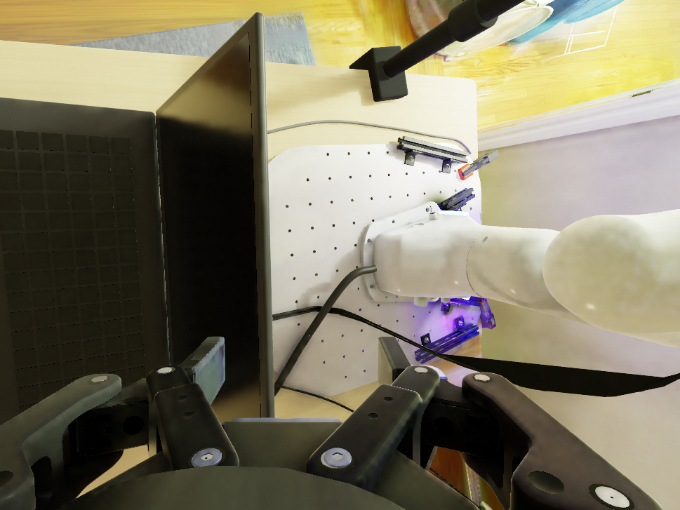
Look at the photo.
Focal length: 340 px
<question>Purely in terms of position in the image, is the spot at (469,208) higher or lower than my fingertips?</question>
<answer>Higher.</answer>
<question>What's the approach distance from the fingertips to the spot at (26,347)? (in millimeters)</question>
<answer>Roughly 162 millimeters.</answer>
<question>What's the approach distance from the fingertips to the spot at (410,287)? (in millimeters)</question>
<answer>Roughly 382 millimeters.</answer>
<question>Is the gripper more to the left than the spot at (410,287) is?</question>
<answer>Yes.</answer>
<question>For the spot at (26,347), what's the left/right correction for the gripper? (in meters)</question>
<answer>Left by 0.28 meters.</answer>
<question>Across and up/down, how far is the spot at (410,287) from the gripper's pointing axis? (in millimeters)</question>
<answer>Right by 147 millimeters / down by 40 millimeters.</answer>
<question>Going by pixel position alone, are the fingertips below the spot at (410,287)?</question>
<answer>Yes.</answer>
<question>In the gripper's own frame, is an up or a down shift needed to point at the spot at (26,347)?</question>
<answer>Down.</answer>
